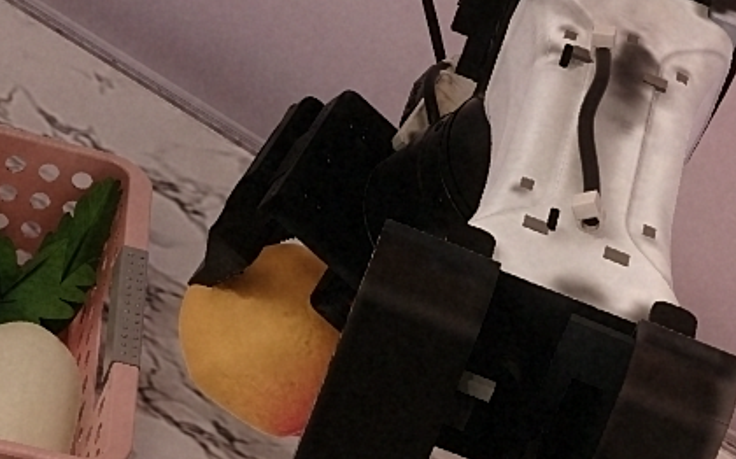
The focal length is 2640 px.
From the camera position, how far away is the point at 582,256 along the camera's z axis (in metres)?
0.64

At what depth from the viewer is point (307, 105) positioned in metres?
0.96

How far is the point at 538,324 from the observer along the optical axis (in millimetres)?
627

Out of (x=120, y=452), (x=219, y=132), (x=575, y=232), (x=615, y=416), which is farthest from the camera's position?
(x=219, y=132)

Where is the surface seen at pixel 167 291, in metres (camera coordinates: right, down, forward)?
(-0.093, 0.029, 1.228)

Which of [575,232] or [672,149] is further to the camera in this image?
[672,149]

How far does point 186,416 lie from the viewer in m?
1.16

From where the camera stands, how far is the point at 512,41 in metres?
0.77

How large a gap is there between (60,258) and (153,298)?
0.277 ft

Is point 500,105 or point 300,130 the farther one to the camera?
point 300,130

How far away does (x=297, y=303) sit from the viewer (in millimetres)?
974

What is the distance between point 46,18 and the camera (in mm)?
1395

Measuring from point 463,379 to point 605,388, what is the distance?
0.129 ft

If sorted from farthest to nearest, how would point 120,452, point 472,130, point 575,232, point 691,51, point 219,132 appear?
point 219,132
point 120,452
point 472,130
point 691,51
point 575,232

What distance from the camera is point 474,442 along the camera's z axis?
0.65m

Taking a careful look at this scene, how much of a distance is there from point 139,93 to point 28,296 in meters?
0.24

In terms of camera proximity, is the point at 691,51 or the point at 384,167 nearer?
the point at 691,51

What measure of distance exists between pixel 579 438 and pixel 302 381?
352 millimetres

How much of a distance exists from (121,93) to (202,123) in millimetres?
51

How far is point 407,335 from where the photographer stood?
602 mm

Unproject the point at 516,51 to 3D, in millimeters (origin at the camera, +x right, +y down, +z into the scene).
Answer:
(43, -51, 760)

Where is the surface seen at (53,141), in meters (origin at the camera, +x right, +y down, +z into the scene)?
(-0.137, -0.038, 1.147)

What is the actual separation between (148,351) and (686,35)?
0.49 metres
